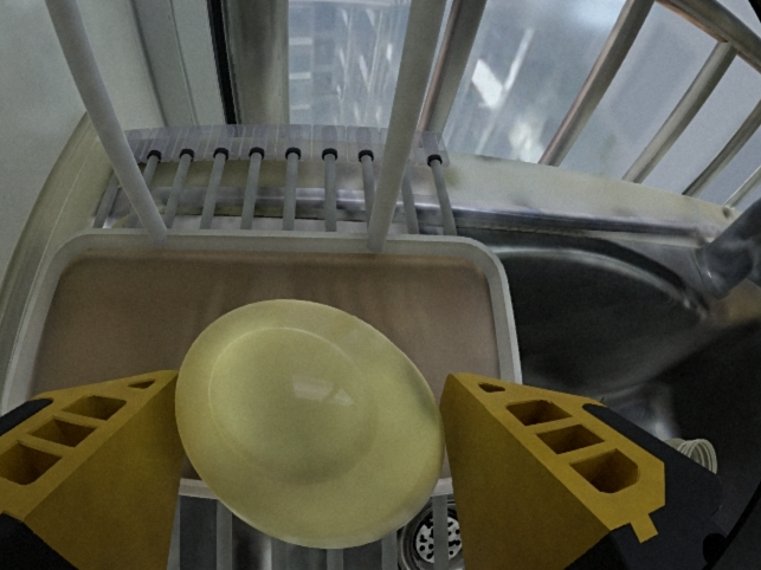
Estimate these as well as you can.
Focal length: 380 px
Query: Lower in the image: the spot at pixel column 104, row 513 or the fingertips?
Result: the spot at pixel column 104, row 513
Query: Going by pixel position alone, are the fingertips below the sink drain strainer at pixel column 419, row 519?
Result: no
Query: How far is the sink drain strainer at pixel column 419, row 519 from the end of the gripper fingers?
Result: about 0.293 meters
